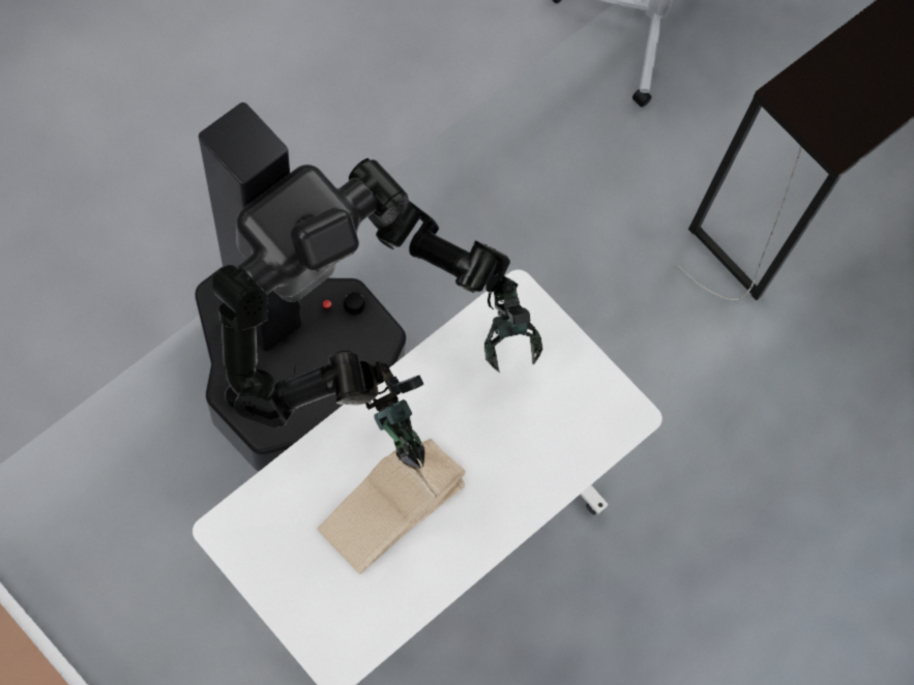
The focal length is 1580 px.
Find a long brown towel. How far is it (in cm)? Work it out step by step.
Position in the image: (392, 487)
Endpoints: (334, 547), (445, 454)
Size in the image = √((445 − 334)² + (547 − 454)²) = 145 px
True size ≈ 39.2 cm
Depth = focal length × true size / size in the image = 1580 × 39.2 / 145 = 427.1 cm
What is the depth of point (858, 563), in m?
5.02
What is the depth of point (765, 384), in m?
5.21
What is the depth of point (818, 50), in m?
4.56
